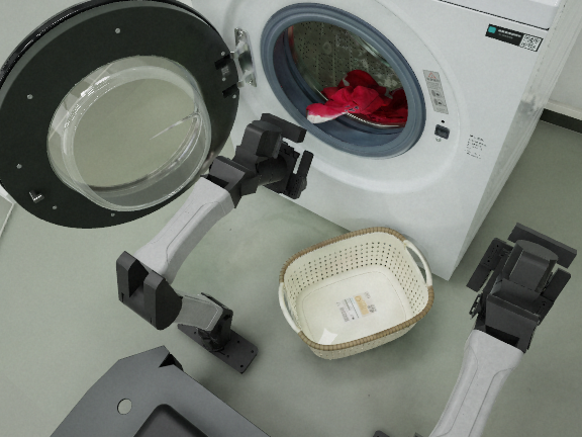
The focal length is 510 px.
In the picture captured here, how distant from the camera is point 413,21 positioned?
0.706 metres

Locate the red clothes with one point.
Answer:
(356,82)

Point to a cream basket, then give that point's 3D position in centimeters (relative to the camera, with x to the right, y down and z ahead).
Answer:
(327, 307), at (8.6, 20.8, 121.5)

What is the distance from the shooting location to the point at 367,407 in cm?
110.0

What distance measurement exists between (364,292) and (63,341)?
0.744 metres

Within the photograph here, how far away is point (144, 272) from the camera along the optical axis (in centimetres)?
83.8

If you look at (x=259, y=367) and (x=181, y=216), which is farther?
(x=259, y=367)

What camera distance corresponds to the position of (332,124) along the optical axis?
42.90 inches

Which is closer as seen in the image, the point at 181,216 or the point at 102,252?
the point at 181,216

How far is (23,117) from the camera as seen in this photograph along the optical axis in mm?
776

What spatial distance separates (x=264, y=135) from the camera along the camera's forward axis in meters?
0.895

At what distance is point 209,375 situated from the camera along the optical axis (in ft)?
3.799

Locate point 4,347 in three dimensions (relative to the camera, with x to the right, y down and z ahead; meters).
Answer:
(-0.712, 0.321, 1.231)

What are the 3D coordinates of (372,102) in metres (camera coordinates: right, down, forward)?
(0.169, -0.242, 1.086)

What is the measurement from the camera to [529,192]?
4.412 feet

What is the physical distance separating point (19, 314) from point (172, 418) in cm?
67.2

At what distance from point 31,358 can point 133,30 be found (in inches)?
33.51

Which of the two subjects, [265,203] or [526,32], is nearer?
[526,32]

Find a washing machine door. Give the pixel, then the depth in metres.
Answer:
[57,117], 0.807 metres

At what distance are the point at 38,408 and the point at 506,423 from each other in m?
1.019
